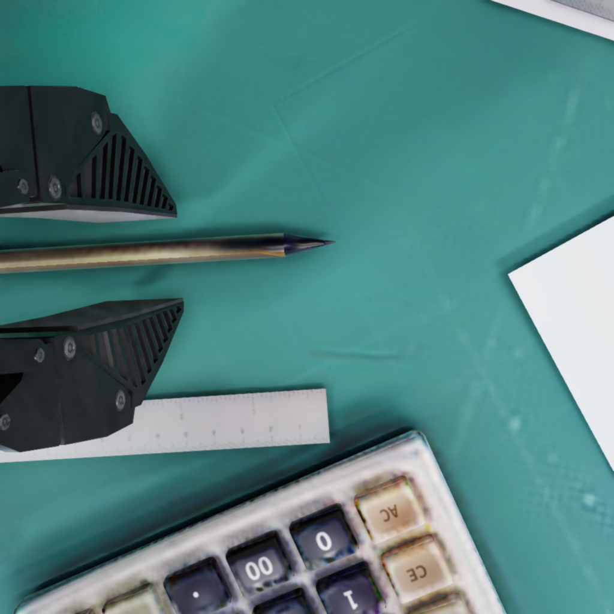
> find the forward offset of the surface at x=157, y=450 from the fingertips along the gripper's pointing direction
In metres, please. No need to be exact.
about 0.01 metres
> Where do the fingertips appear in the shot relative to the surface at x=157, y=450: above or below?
above
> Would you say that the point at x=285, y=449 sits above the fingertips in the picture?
nope
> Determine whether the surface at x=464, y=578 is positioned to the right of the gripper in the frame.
yep
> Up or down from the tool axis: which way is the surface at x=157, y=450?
down
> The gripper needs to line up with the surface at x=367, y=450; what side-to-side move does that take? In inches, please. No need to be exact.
right by 3 inches
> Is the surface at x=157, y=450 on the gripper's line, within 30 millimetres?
nope
